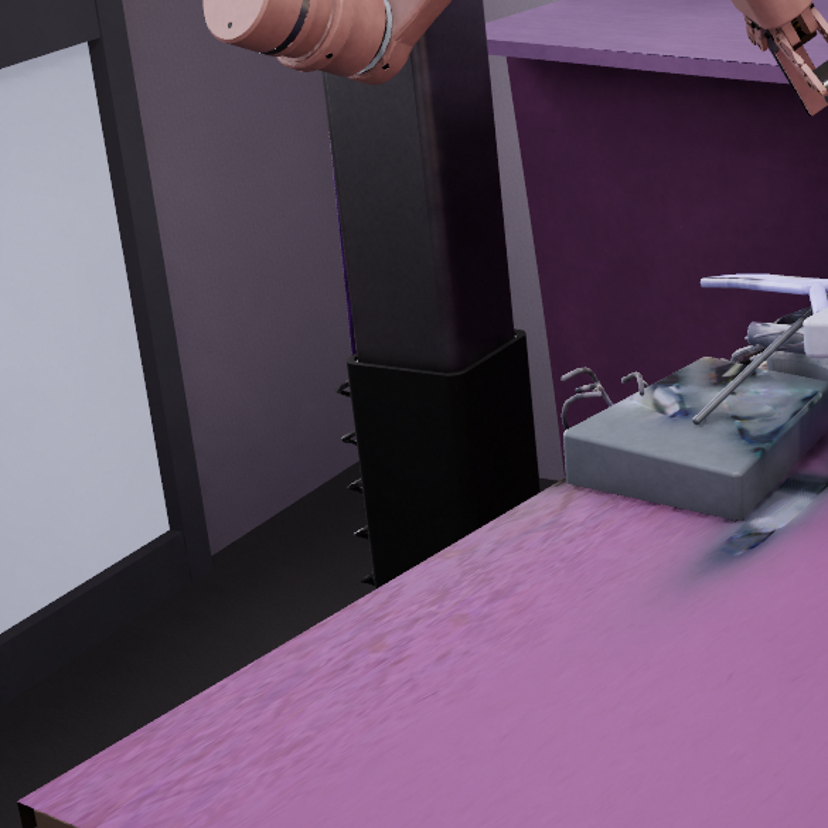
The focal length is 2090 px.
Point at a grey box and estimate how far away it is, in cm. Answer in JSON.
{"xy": [729, 445], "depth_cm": 123.2}
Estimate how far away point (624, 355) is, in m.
2.662
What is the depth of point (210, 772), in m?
0.997
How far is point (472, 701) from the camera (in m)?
1.040
